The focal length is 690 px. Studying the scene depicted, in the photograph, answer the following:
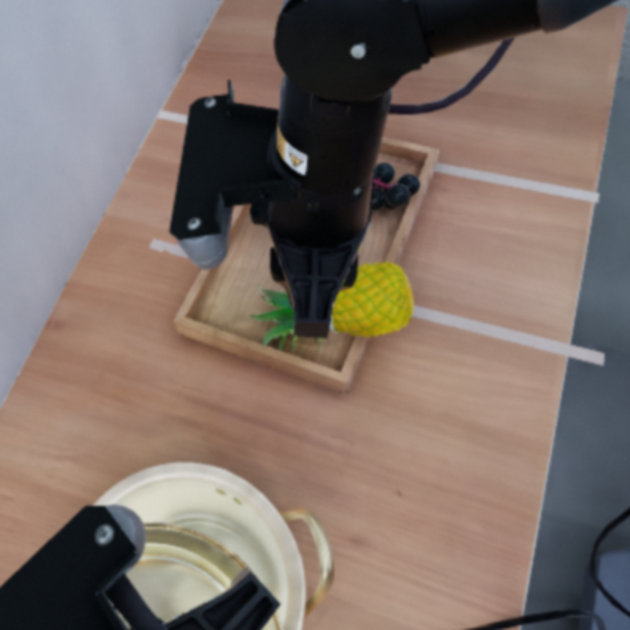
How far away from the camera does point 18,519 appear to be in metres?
0.533

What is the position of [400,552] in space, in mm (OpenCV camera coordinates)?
(59, 175, 527)

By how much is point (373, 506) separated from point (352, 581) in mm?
57

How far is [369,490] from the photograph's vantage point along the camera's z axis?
548 millimetres

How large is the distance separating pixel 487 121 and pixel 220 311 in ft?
1.116

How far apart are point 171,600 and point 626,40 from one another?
2.547 feet

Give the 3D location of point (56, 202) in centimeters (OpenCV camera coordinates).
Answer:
(-23.1, -10.0, 58.4)

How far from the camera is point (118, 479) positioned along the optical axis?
549 millimetres

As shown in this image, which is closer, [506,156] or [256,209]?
[256,209]

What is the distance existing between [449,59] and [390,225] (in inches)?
9.33

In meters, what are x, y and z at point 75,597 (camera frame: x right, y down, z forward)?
(-0.096, 0.113, 0.265)

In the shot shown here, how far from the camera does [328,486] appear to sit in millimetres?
550

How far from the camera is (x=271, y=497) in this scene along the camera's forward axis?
0.545m

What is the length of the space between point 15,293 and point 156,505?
216 millimetres

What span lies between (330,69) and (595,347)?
1249 mm

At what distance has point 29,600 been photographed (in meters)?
0.263

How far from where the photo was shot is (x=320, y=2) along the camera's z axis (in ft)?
0.913

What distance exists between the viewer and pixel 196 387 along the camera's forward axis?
0.588 m

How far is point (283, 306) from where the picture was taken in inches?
22.20
